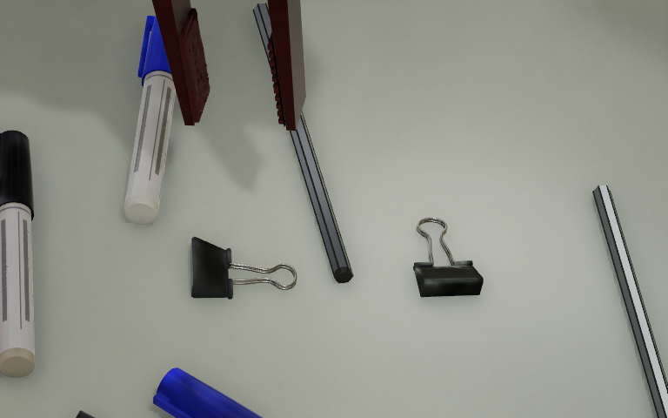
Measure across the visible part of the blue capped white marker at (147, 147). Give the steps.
Real span ≈ 1.4 cm
Edge pixels: (134, 145), (166, 150)
Span in the image = sqrt((166 - 134)^2 + (150 - 145)^2) = 32 px
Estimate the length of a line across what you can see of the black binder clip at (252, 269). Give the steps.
Real span ≈ 4.7 cm
Edge pixels: (190, 267), (296, 272)
Span in the image = sqrt((296 - 190)^2 + (272 - 267)^2) = 106 px
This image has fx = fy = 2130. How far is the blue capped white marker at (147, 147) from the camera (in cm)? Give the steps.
Distance = focal length * real span / span in the image = 2130 * 1.4 / 32 = 93.2 cm
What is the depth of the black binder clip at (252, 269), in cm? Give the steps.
Distance = focal length * real span / span in the image = 2130 * 4.7 / 106 = 94.4 cm
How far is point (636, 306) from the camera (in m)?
0.91
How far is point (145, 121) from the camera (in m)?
0.94
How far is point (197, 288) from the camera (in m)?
0.89
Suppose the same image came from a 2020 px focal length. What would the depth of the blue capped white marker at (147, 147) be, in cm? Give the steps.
Distance = focal length * real span / span in the image = 2020 * 1.4 / 32 = 88.4 cm
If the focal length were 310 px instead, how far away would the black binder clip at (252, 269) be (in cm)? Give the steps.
Distance = focal length * real span / span in the image = 310 * 4.7 / 106 = 13.7 cm
